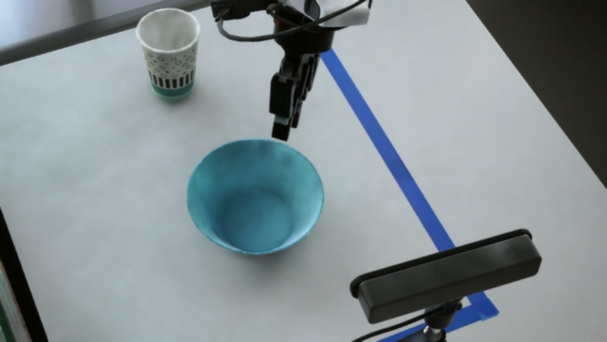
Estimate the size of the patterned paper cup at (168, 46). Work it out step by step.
Actual size ≈ 13.1 cm
Opposite edges: (168, 8), (168, 101)
Size in the image = 101 - 8 = 93 px
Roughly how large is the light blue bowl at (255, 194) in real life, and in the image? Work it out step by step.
Actual size ≈ 17.3 cm
Opposite edges: (186, 196), (323, 196)
Size in the image = 323 - 186 = 137 px
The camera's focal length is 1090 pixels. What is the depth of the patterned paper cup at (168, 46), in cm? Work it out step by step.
Depth = focal length · actual size / size in the image = 1090 · 13.1 / 93 = 153.5 cm
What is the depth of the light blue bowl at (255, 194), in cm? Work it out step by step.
Depth = focal length · actual size / size in the image = 1090 · 17.3 / 137 = 137.6 cm
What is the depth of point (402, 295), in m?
0.911
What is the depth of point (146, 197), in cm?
144.5
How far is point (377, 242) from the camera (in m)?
1.419
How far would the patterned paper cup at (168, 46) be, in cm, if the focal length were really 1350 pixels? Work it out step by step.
Depth = focal length · actual size / size in the image = 1350 · 13.1 / 93 = 190.2 cm
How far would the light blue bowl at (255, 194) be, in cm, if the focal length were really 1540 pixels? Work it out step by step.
Depth = focal length · actual size / size in the image = 1540 · 17.3 / 137 = 194.5 cm
